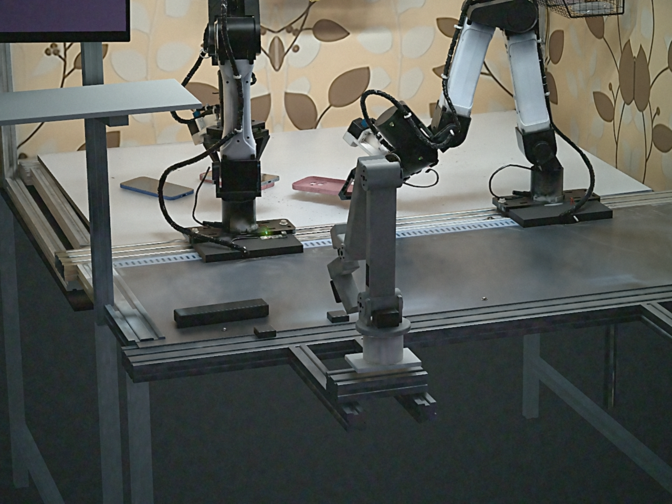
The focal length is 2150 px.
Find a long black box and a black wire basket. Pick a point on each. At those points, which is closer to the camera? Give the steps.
Long black box: pixel (256, 309), depth ≈ 351.0 cm
Black wire basket: pixel (623, 6), depth ≈ 432.2 cm
Compare the depths: 351.0 < 432.2
Closer to the camera: long black box
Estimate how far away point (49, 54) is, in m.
4.511
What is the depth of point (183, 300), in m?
3.602
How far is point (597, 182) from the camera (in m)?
4.268
